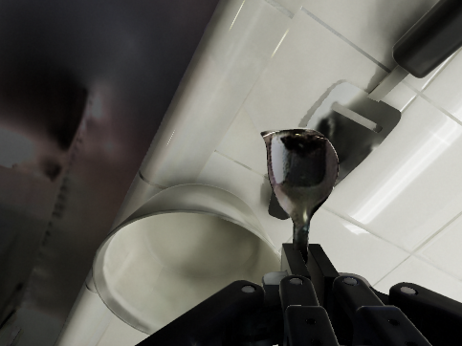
Q: vertical offset, wrist-cam image, gripper line to the black handled utensil at [450, 19]
A rough figure will do.
A: Offset is 12 centimeters up.
Q: if the hand moves 2 centimeters straight ahead, does it still fall short of the black handled utensil at [450, 19]
A: Yes.
Q: Give the horizontal offset in the image from the fingertips to the black handled utensil at [450, 19]. A rough figure will do.
A: From here, 8 centimeters right.
